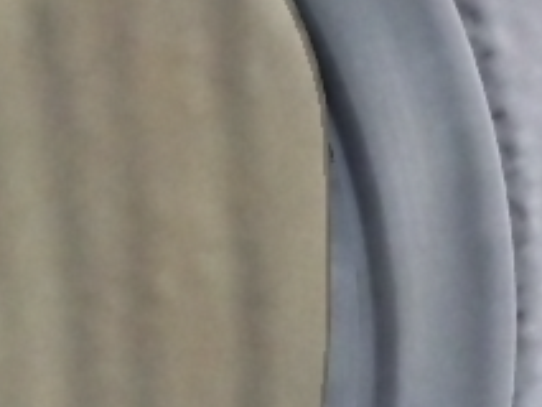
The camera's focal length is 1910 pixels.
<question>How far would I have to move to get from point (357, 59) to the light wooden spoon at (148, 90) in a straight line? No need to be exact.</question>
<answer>2 centimeters</answer>
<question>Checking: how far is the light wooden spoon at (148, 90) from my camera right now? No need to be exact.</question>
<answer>12 centimeters</answer>
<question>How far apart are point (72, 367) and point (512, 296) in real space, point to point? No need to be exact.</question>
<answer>3 centimeters</answer>
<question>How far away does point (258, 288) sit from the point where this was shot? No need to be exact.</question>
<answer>12 centimeters</answer>
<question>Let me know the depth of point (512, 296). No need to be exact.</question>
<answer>14 centimeters</answer>
